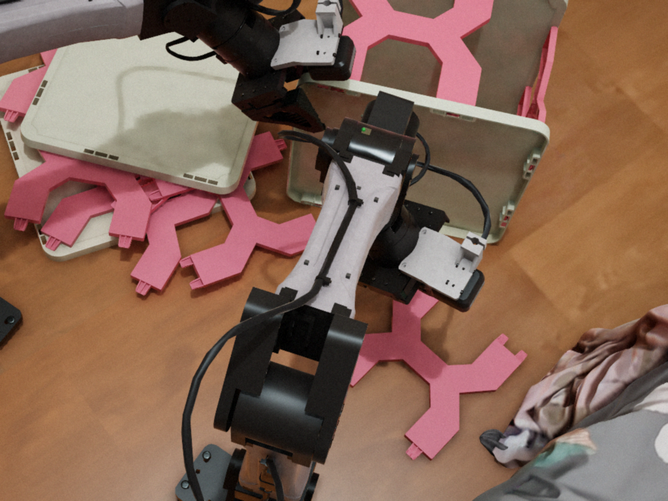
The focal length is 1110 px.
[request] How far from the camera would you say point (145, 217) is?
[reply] From the viewpoint of this photo, point (145, 217) is 130 centimetres away.
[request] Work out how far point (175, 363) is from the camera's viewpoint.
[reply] The distance from the camera to point (175, 363) is 128 centimetres.
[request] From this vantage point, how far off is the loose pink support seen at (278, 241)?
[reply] The loose pink support seen at (278, 241) is at a depth of 133 centimetres.
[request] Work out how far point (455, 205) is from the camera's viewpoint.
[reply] The range from the camera to point (455, 205) is 132 centimetres.
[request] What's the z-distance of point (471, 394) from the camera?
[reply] From where the picture was taken, point (471, 394) is about 129 centimetres away.
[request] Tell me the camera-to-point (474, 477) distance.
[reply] Point (474, 477) is at a depth of 125 centimetres.
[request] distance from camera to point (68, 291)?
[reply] The estimated depth of point (68, 291) from the camera is 130 centimetres.
